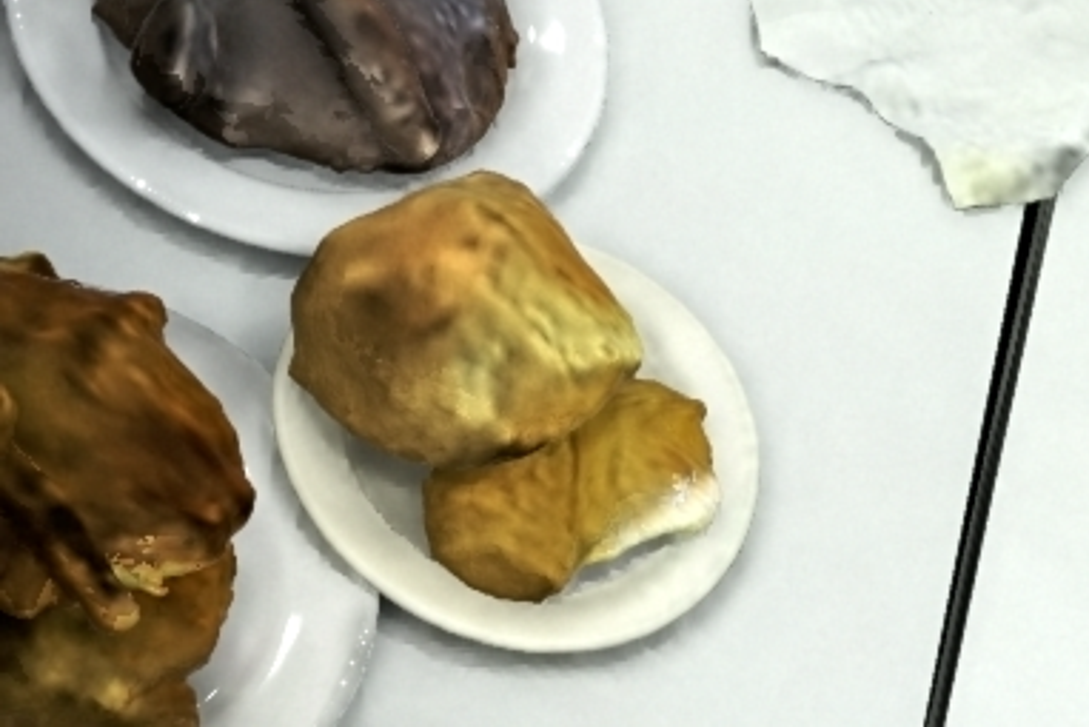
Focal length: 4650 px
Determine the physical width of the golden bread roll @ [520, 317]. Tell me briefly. Width-wise, the golden bread roll @ [520, 317] comes in at 0.09 meters.
